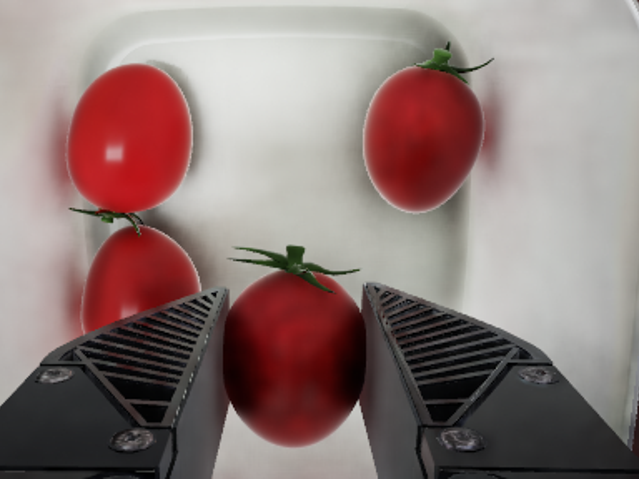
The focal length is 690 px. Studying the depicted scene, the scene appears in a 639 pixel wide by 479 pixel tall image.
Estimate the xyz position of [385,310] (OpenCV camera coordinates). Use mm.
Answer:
(12, 13, 129)

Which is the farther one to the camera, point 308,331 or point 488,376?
point 308,331

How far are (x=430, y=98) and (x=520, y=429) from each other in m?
0.09

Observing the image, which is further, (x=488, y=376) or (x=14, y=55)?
(x=14, y=55)

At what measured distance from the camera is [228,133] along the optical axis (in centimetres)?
18.4

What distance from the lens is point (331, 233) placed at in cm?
19.1

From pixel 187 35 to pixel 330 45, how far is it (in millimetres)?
38

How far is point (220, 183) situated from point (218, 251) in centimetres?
1.9

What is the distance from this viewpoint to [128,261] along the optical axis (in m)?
0.17

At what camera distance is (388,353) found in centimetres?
11.1

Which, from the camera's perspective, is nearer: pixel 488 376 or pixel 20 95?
pixel 488 376

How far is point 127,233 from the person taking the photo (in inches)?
6.72

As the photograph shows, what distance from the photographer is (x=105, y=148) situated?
15.6cm

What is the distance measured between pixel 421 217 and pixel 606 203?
0.08 metres

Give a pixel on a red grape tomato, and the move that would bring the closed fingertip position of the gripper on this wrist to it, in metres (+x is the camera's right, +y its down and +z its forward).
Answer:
(313, 330), offset (0.004, -0.006, -0.021)

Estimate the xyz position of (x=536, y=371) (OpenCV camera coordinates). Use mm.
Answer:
(32, 20, 103)

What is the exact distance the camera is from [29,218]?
147 mm

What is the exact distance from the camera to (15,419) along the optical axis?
0.282ft
